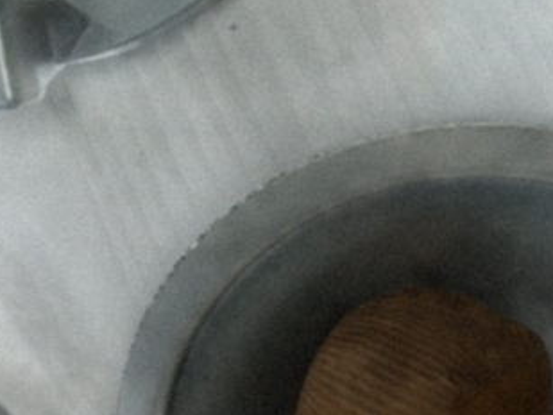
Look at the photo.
Question: depth from camera for pixel (140, 88)
Answer in cm. Leave out the unit.
Answer: 15.3

Question: Tell me the distance from the viewpoint to pixel (387, 79). Answer in cm. Leave out the unit.
Answer: 14.2

Question: Estimate the camera's range to pixel (387, 313). Answer in cm. Leave out the unit.
Answer: 17.9

Question: Give me the depth of pixel (95, 215). Answer in cm. Leave out the unit.
Answer: 16.4

Question: I need the actual distance from pixel (297, 156) to pixel (140, 88), not the on-screen one. Answer in cm. Leave out the unit.
Answer: 3.5

